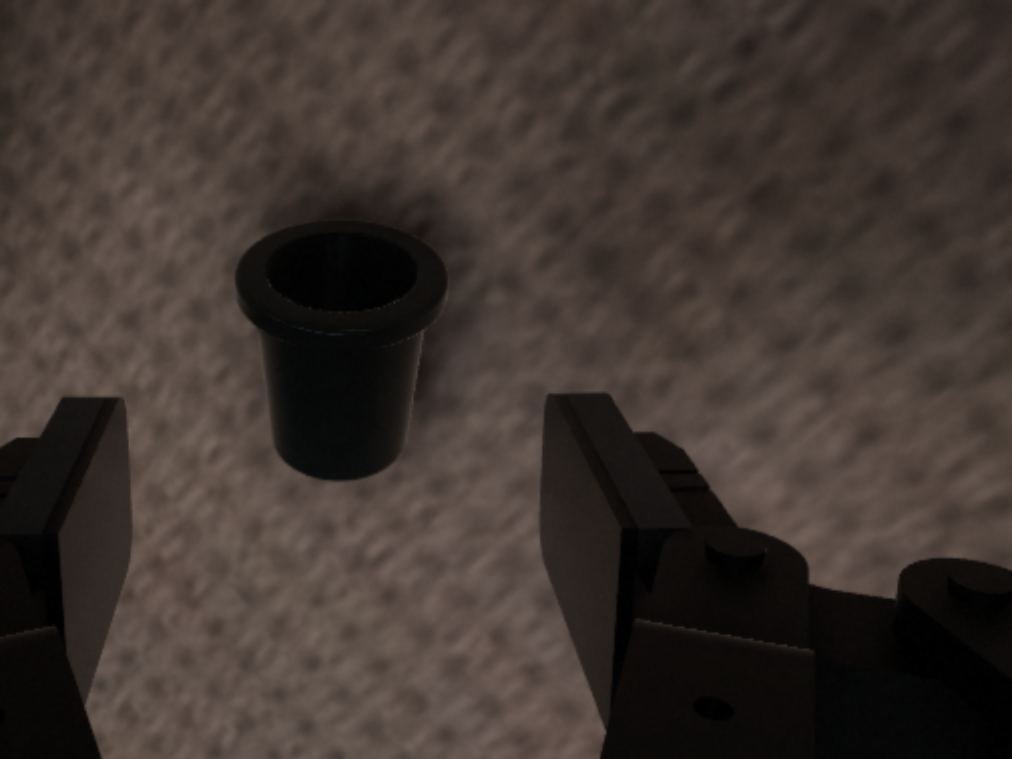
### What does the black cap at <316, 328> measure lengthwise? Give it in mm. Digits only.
37

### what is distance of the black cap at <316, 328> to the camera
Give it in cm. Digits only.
16.5

